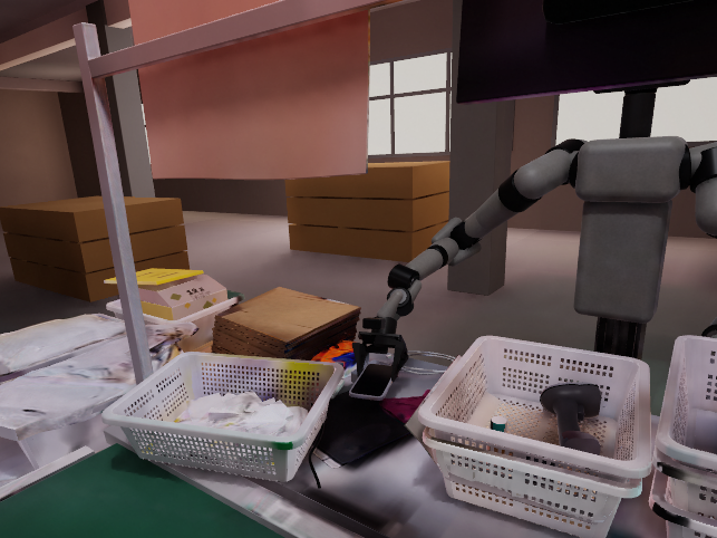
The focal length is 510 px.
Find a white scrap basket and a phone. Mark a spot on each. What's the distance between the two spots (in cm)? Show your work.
White scrap basket: pixel (191, 374), depth ≈ 118.0 cm
Phone: pixel (375, 375), depth ≈ 116.1 cm
Offset across the image ≈ 42.8 cm
Depth offset = 118.0 - 116.1 = 1.9 cm
Total distance = √(offset across the image² + depth offset²) = √(42.8² + 1.9²) = 42.8 cm
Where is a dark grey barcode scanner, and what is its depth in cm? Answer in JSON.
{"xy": [562, 403], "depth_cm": 93.1}
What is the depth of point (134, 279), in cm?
110.0
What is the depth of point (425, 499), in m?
0.82
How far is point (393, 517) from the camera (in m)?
0.79
